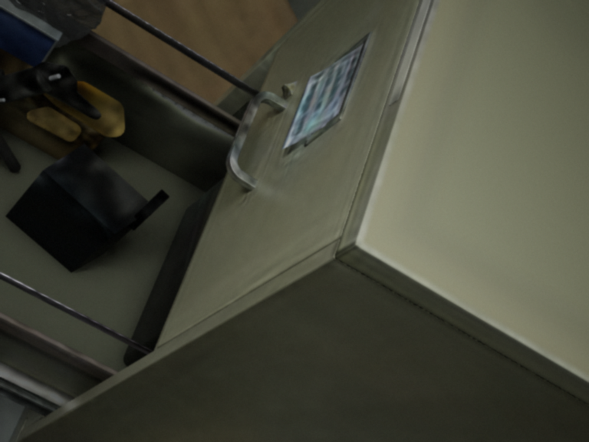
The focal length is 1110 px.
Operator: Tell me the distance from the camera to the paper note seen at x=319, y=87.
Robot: 889 millimetres
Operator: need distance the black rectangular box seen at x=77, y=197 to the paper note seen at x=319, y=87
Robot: 354 millimetres
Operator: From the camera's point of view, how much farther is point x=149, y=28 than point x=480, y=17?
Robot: 340 millimetres
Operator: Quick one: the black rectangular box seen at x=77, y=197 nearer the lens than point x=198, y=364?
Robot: nope
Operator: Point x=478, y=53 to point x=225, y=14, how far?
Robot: 933 millimetres
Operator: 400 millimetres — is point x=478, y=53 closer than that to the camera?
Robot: nope
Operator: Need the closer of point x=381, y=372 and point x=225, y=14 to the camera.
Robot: point x=381, y=372
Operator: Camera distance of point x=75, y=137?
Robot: 1214 millimetres
